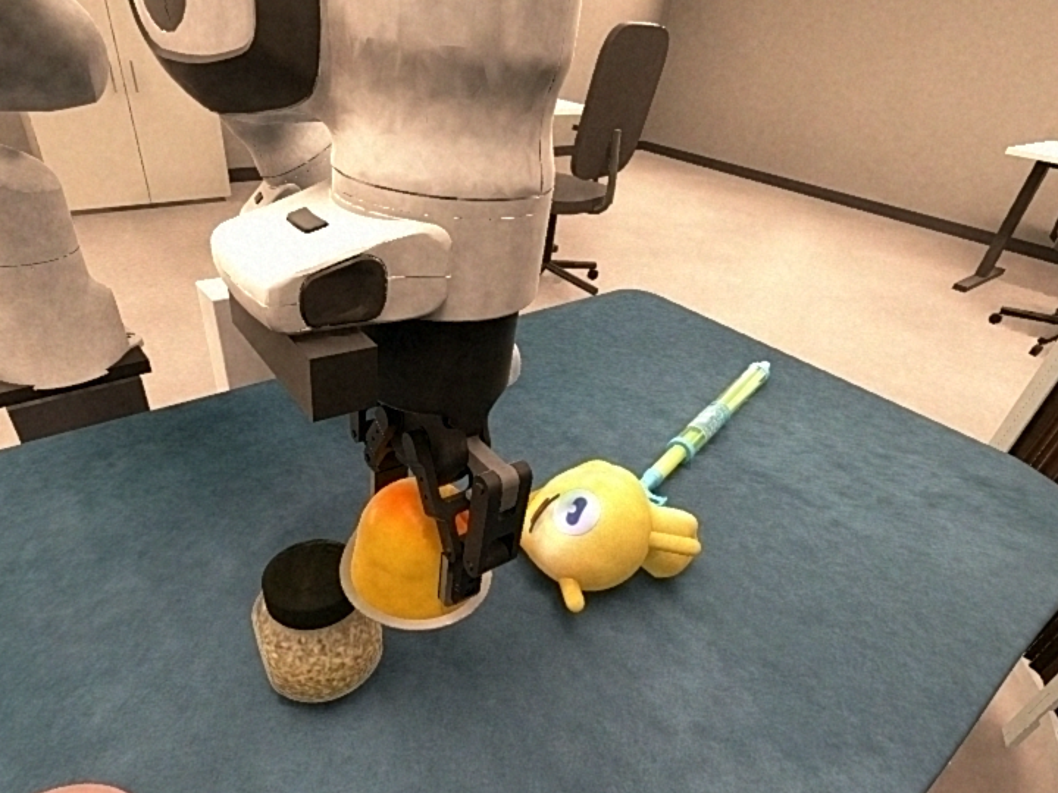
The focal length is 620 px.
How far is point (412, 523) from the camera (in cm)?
32.6
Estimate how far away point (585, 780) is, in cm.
41.4
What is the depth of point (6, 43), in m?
0.551
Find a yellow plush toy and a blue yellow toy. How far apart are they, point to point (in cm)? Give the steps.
Yellow plush toy: at (576, 539), depth ≈ 48.0 cm
Blue yellow toy: at (756, 373), depth ≈ 85.3 cm
Gap across the image ≈ 34.2 cm
Depth gap = 85.3 - 48.0 = 37.3 cm
Straight-line distance = sqrt(gap across the image^2 + depth gap^2) = sqrt(34.2^2 + 37.3^2) = 50.6 cm
